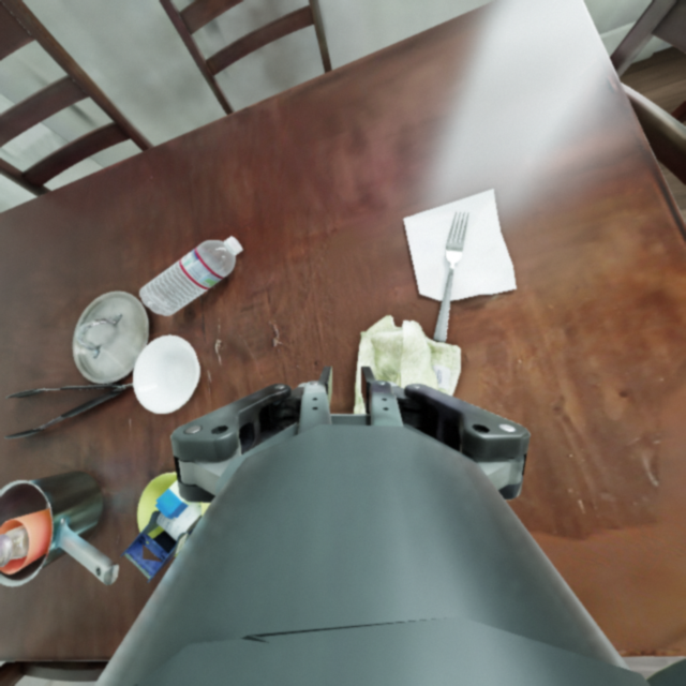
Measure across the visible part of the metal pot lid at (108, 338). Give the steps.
True span: about 19.1 cm
Opposite edges: (87, 378), (132, 295)
Span in the image = sqrt((132 - 87)^2 + (378 - 295)^2) = 94 px
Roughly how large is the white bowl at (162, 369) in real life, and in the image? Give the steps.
True span: about 13.5 cm
Opposite edges: (148, 409), (183, 340)
Span in the image = sqrt((183 - 148)^2 + (409 - 340)^2) = 77 px
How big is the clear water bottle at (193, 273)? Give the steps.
True span: about 17.8 cm
Opposite edges: (149, 307), (230, 247)
Span in the image = sqrt((230 - 149)^2 + (307 - 247)^2) = 101 px
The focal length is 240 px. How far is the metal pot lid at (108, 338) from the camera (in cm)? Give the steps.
Depth = focal length * true span / span in the image = 240 * 19.1 / 94 = 48.8 cm
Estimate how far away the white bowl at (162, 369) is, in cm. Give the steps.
Depth = focal length * true span / span in the image = 240 * 13.5 / 77 = 42.1 cm
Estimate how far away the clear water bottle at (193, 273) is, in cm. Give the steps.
Depth = focal length * true span / span in the image = 240 * 17.8 / 101 = 42.3 cm
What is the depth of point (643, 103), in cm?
40.2
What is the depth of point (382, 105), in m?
0.448
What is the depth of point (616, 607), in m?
0.293
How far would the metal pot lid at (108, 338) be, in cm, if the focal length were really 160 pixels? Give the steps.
Depth = focal length * true span / span in the image = 160 * 19.1 / 94 = 32.5 cm
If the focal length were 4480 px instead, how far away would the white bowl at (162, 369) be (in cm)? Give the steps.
Depth = focal length * true span / span in the image = 4480 * 13.5 / 77 = 785.5 cm
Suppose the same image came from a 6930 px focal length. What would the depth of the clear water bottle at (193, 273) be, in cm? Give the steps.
Depth = focal length * true span / span in the image = 6930 * 17.8 / 101 = 1221.3 cm
